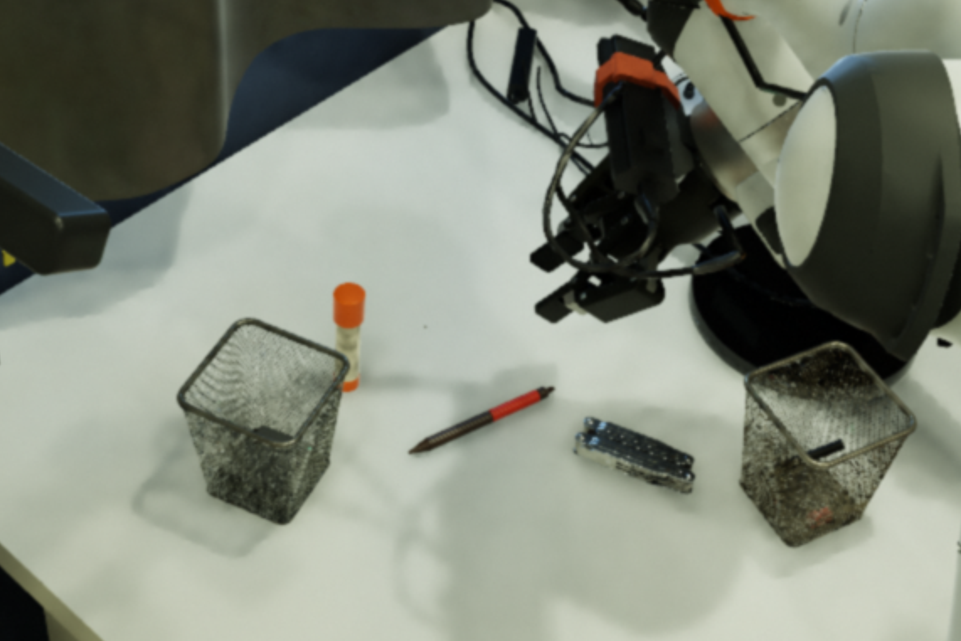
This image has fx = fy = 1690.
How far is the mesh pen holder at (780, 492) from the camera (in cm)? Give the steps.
True size ≈ 13.6 cm
Edges: (749, 496), (879, 377)
Apparent size = √((879 − 749)² + (496 − 377)²) = 176 px
Distance = focal length × true size ÷ apparent size = 1690 × 13.6 ÷ 176 = 130.6 cm
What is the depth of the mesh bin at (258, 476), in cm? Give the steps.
True size ≈ 13.5 cm
Edges: (222, 501), (294, 333)
Apparent size = √((294 − 222)² + (501 − 333)²) = 183 px
Distance = focal length × true size ÷ apparent size = 1690 × 13.5 ÷ 183 = 124.7 cm
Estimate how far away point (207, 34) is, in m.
1.253
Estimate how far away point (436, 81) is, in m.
1.651
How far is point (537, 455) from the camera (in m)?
1.301
